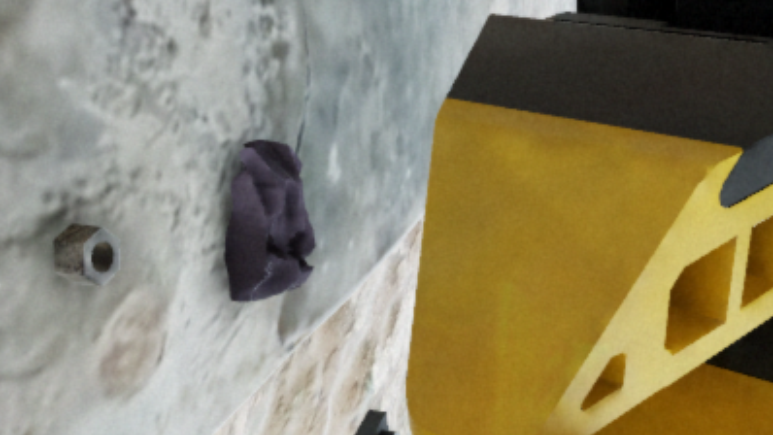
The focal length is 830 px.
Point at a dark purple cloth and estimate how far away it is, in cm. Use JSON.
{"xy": [274, 243], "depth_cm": 38.2}
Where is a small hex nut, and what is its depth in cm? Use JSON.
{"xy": [98, 247], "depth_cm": 27.5}
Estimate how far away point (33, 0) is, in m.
0.250
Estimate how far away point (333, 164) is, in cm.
46.2
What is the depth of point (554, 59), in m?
0.107
